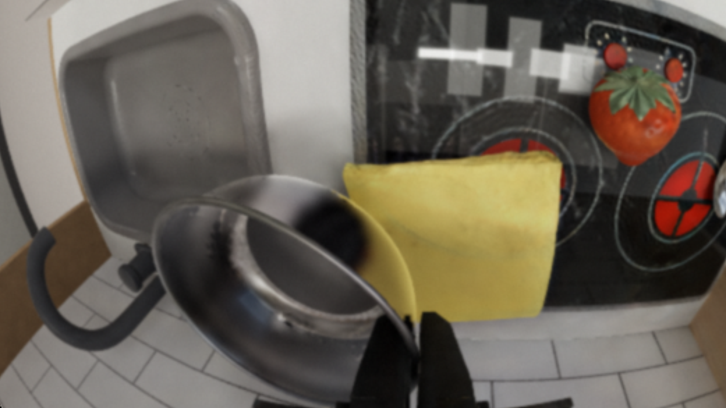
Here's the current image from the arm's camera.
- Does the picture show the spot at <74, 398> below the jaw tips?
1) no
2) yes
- 2) yes
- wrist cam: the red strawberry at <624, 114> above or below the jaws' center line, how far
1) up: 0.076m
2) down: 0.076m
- 1) up: 0.076m
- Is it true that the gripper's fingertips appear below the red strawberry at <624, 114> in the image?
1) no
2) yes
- 2) yes
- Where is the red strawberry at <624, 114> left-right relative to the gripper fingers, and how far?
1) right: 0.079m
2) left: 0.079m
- 1) right: 0.079m
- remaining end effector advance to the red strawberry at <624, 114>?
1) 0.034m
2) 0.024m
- 2) 0.024m
